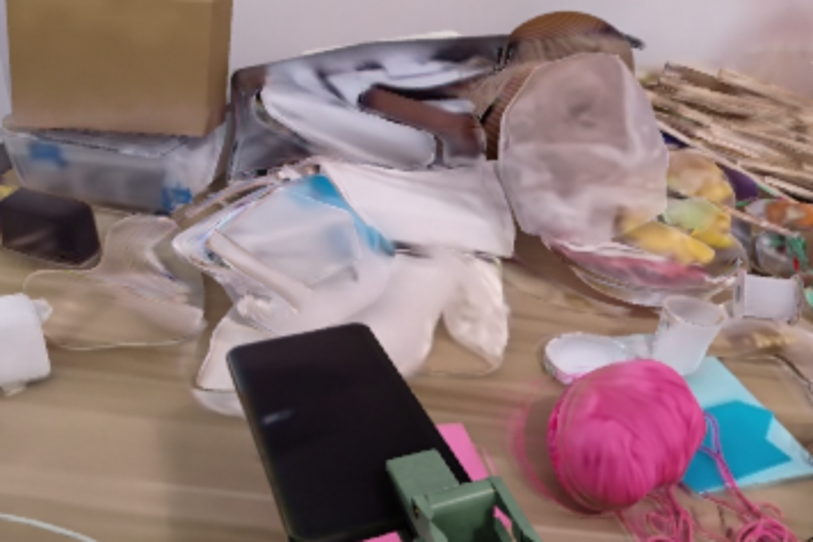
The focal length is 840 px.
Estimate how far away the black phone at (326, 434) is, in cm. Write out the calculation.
Actual span ≈ 8.0 cm
Endpoints: (258, 458), (420, 403)
Span in pixels = √((420 - 258)² + (458 - 403)²) = 171 px
Distance from the camera = focal length · actual span / span in pixels = 840 · 8.0 / 171 = 39.3 cm
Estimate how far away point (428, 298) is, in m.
0.637
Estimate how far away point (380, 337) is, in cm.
59.8
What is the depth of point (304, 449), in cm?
37.9
